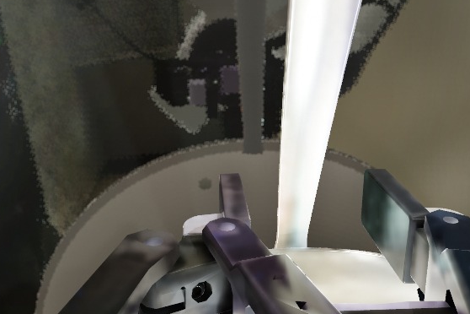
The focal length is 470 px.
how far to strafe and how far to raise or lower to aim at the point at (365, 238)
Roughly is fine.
right: 2 in, down: 2 in
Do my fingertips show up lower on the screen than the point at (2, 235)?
no
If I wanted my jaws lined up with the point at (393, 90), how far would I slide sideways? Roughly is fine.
right: 2 in
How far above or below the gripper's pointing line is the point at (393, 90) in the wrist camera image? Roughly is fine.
up: 1 in
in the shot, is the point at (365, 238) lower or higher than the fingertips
lower
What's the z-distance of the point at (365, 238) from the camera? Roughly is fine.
10 in
